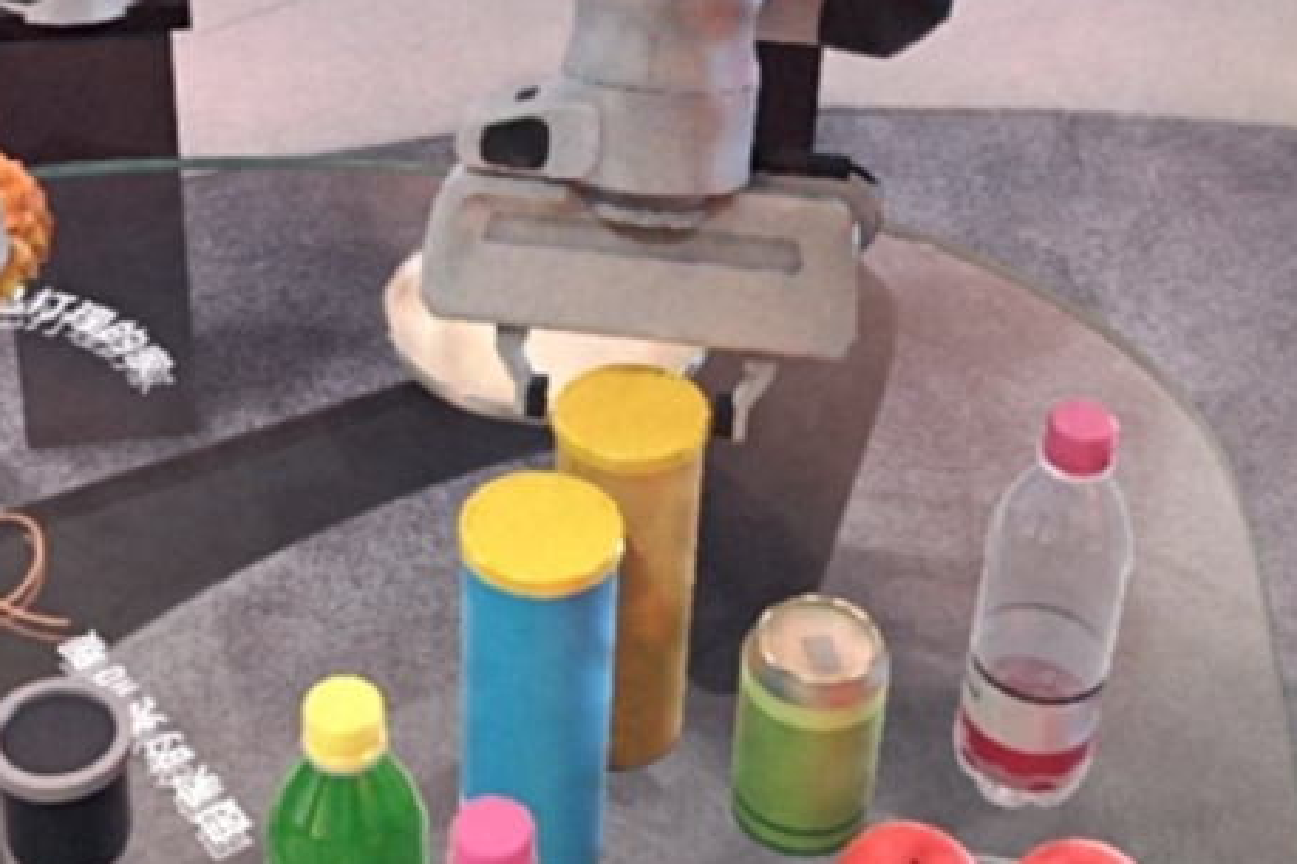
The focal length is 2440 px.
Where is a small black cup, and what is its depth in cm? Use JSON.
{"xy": [46, 783], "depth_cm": 109.6}
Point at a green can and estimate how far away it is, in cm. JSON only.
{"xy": [819, 805], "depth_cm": 112.5}
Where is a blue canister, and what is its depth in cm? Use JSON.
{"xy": [559, 720], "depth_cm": 106.8}
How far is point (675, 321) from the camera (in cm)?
109.7
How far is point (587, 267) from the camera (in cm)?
109.7
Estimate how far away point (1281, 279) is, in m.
2.226
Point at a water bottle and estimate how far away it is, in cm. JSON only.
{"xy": [1020, 723], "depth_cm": 113.7}
